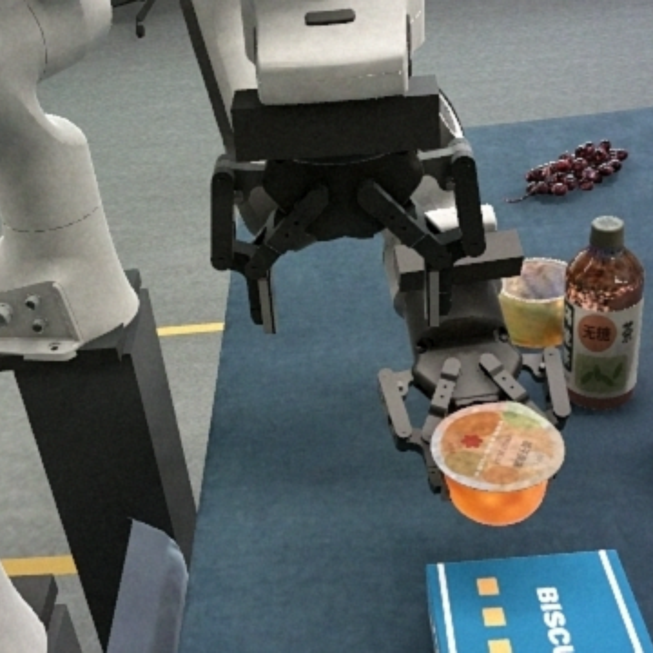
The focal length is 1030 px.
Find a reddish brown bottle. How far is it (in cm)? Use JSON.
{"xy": [599, 380], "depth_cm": 93.0}
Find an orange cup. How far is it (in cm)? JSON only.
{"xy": [488, 485], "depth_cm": 68.3}
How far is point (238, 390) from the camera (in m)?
1.06
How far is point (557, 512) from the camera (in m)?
0.85
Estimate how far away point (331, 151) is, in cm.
45.6
